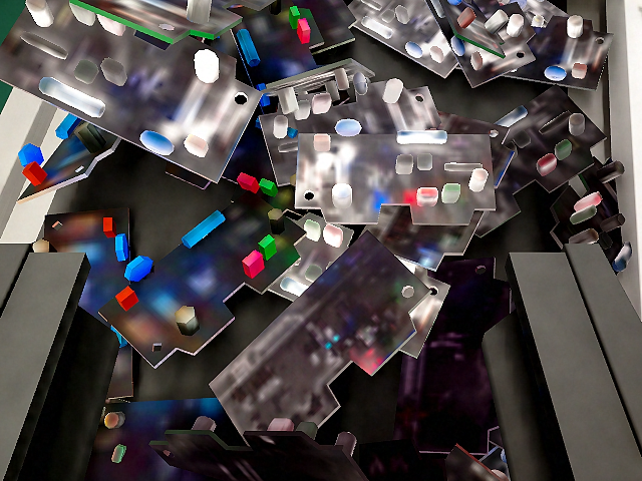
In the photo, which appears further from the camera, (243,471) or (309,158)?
(309,158)

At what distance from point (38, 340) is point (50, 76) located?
0.14 metres

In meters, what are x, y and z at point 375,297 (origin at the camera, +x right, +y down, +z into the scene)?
(0.018, 0.018, 0.207)

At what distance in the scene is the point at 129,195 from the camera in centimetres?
27.4

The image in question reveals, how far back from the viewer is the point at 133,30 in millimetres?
201

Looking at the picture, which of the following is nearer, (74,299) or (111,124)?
(74,299)

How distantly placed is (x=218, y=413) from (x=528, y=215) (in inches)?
6.86

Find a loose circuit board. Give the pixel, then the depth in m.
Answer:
(182, 125), 0.198 m

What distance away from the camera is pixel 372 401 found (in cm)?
26.2

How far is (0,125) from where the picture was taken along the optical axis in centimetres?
31.2

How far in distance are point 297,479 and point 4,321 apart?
0.456 ft

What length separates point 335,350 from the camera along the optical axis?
205 mm

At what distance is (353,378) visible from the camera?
0.26m

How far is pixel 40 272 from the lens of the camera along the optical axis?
83mm

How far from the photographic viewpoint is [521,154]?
10.59 inches

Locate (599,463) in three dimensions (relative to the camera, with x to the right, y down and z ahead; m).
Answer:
(0.028, 0.023, 0.065)

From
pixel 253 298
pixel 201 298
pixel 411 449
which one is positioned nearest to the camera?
pixel 411 449
